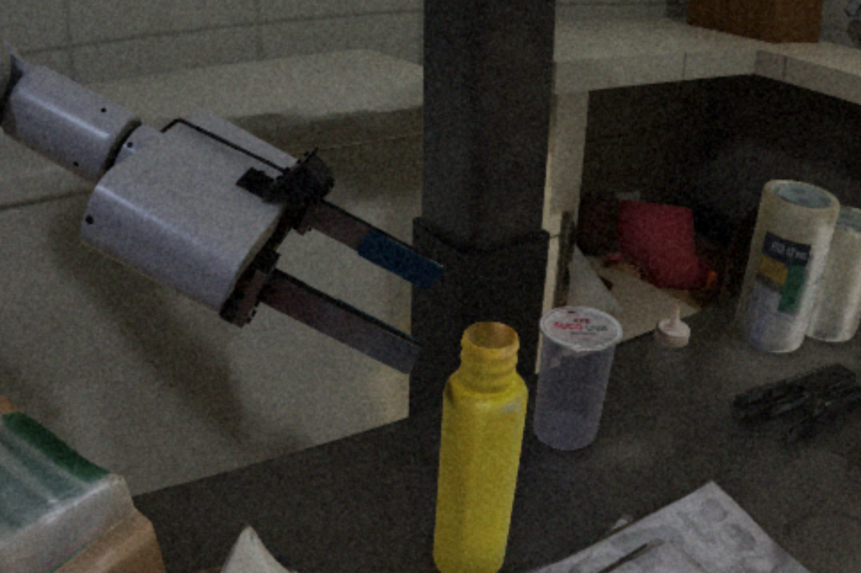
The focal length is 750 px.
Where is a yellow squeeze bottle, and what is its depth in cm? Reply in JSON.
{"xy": [472, 442], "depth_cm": 45.6}
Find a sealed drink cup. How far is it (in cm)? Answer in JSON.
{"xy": [564, 342], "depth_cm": 61.1}
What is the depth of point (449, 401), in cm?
46.1
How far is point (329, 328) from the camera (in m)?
0.40
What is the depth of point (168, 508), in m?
0.59
